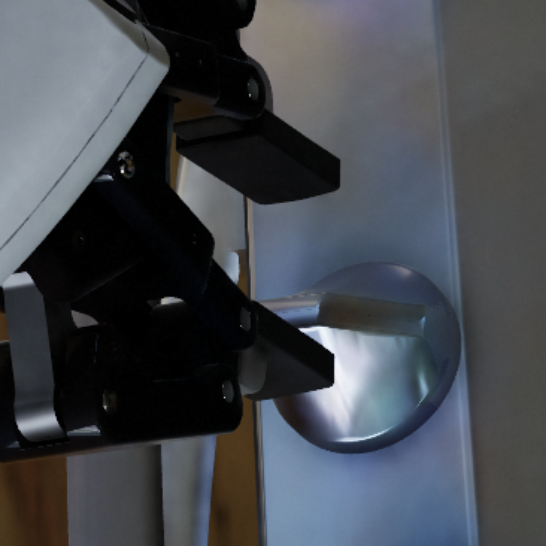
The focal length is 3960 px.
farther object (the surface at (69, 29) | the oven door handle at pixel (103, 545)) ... oven door handle at pixel (103, 545)
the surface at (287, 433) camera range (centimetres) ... 92.1
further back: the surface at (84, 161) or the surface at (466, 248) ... surface at (466, 248)
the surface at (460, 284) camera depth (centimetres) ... 91.9
